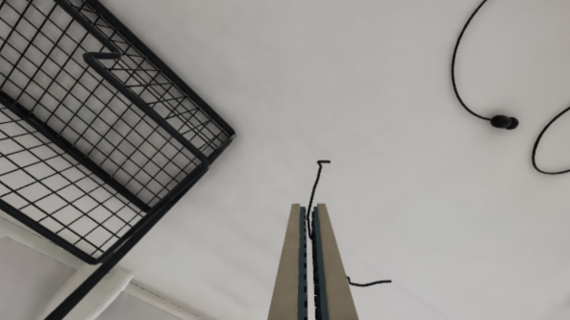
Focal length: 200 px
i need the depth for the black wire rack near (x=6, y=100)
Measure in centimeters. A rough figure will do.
It's about 16 centimeters away.

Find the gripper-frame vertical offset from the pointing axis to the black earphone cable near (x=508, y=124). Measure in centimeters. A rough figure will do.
Estimate: 4 centimeters up.

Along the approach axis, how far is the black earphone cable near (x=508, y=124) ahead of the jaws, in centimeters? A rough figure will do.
Approximately 7 centimeters.

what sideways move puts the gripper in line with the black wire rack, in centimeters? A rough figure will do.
Just about 24 centimeters left.

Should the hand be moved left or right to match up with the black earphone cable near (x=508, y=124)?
Hmm, right.

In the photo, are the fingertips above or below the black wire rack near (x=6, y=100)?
In the photo, the fingertips are below the black wire rack near (x=6, y=100).

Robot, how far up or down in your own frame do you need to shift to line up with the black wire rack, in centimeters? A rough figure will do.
Estimate: 5 centimeters up.

